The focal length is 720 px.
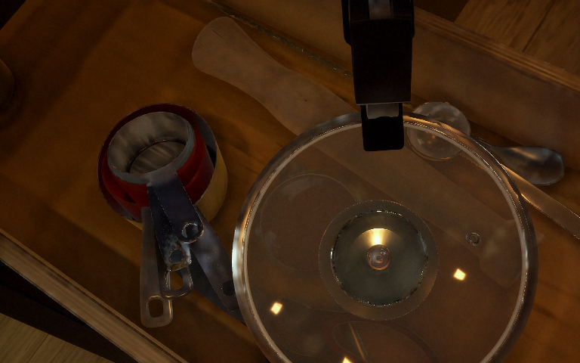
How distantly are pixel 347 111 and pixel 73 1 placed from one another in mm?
278

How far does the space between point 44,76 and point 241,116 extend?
173mm

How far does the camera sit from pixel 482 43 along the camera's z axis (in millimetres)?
429

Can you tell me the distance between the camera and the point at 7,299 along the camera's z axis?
593mm

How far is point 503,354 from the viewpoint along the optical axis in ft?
1.320

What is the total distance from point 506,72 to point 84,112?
32.0cm

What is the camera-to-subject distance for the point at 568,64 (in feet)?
3.869

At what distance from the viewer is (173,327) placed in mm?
483

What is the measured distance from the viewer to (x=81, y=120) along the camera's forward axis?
562 mm

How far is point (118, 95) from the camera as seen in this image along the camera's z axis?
1.856 ft

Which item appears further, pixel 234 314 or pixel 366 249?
pixel 234 314

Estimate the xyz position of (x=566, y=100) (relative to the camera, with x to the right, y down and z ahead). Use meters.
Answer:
(0.160, -0.047, 0.418)

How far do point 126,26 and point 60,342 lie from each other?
27.87 inches

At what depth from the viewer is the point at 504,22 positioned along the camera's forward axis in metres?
1.232

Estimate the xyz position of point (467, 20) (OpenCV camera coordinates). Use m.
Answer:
(0.307, -0.277, 1.246)

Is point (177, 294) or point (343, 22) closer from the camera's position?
point (343, 22)

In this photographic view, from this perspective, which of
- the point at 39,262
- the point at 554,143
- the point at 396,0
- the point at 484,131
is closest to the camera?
the point at 396,0
